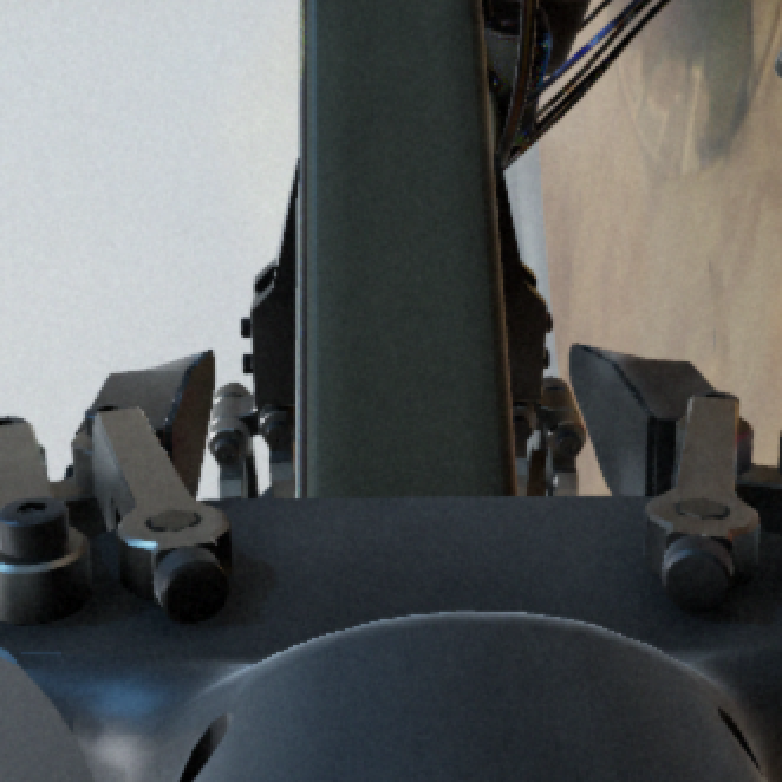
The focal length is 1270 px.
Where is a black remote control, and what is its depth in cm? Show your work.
Pixel: (400, 329)
Opposite edges: (298, 223), (497, 223)
Apparent size = 497 − 298 = 199 px
Physical size ≈ 4.4 cm
Depth = focal length × physical size / apparent size = 1270 × 4.4 / 199 = 28.1 cm
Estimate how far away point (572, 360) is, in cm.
23.0
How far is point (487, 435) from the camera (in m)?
0.26
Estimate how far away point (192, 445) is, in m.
0.20
